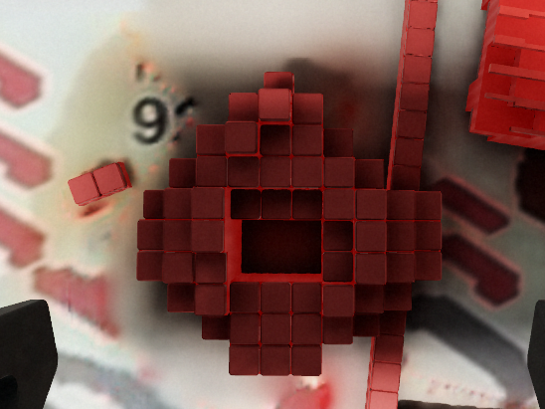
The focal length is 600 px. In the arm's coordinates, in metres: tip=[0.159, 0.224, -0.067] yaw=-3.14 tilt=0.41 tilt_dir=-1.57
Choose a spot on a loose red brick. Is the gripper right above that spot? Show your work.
Loose red brick: pixel (118, 178)
Where the gripper would land: (296, 310)
Offset right in the image ~ -0.047 m
Offset up in the image ~ 0.031 m
Image right, in the arm's axes = (cos(yaw), sin(yaw)) = (cos(-3.14), sin(-3.14)) = (-1.000, -0.002)
Image up, in the arm's axes = (-sin(yaw), cos(yaw)) = (0.002, -1.000)
Move = offset right * image right + offset up * image up = -0.047 * (-1.000, -0.002) + 0.031 * (0.002, -1.000) = (0.047, -0.031) m
Goal = tip + move = (0.159, 0.224) + (0.047, -0.031) = (0.206, 0.193) m
Distance to move = sqrt(0.047**2 + (-0.031)**2) = 0.056 m
Lined up (within 0.02 m)? 0.056 >= 0.02, so no
